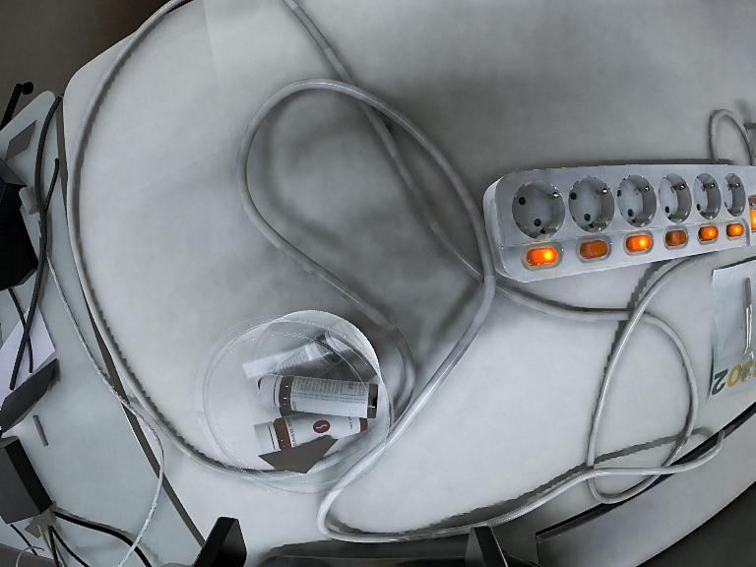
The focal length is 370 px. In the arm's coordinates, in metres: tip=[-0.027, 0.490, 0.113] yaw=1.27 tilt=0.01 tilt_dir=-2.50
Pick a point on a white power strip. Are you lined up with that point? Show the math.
White power strip: pixel (564, 220)
Spot straight below the gripper: (362, 431)
Offset right in the image ≈ 0.132 m
Offset up in the image ≈ 0.126 m
Image right, in the arm's axes = (cos(yaw), sin(yaw)) = (cos(1.27), sin(1.27)) = (0.296, 0.955)
Image up, in the arm's axes = (-sin(yaw), cos(yaw)) = (-0.955, 0.296)
Move = offset right · image right + offset up · image up = 0.132 · (0.296, 0.955) + 0.126 · (-0.955, 0.296) = (-0.081, 0.163) m
Target = tip + move = (-0.027, 0.490) + (-0.081, 0.163) = (-0.108, 0.653) m
Distance to move = √((-0.081)² + 0.163²) = 0.182 m
Lined up (within 0.02 m)? 0.182 ≥ 0.02, so no
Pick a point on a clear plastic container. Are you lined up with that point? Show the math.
Clear plastic container: pixel (356, 335)
Spot straight below the gripper: (362, 431)
Offset right in the image ≈ -0.006 m
Offset up in the image ≈ 0.049 m
Image right, in the arm's axes = (cos(yaw), sin(yaw)) = (cos(1.27), sin(1.27)) = (0.296, 0.955)
Image up, in the arm's axes = (-sin(yaw), cos(yaw)) = (-0.955, 0.296)
Move = offset right · image right + offset up · image up = -0.006 · (0.296, 0.955) + 0.049 · (-0.955, 0.296) = (-0.049, 0.009) m
Target = tip + move = (-0.027, 0.490) + (-0.049, 0.009) = (-0.076, 0.499) m
Distance to move = √((-0.049)² + 0.009²) = 0.050 m
Lined up (within 0.02 m)? 0.050 ≥ 0.02, so no
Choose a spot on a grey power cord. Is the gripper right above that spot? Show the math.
Grey power cord: pixel (366, 104)
Spot straight below the gripper: (362, 431)
Offset right in the image ≈ 0.000 m
Offset up in the image ≈ 0.210 m
Image right, in the arm's axes = (cos(yaw), sin(yaw)) = (cos(1.27), sin(1.27)) = (0.296, 0.955)
Image up, in the arm's axes = (-sin(yaw), cos(yaw)) = (-0.955, 0.296)
Move = offset right · image right + offset up · image up = 0.000 · (0.296, 0.955) + 0.210 · (-0.955, 0.296) = (-0.201, 0.062) m
Target = tip + move = (-0.027, 0.490) + (-0.201, 0.062) = (-0.228, 0.552) m
Distance to move = √((-0.201)² + 0.062²) = 0.210 m
Lined up (within 0.02 m)? 0.210 ≥ 0.02, so no
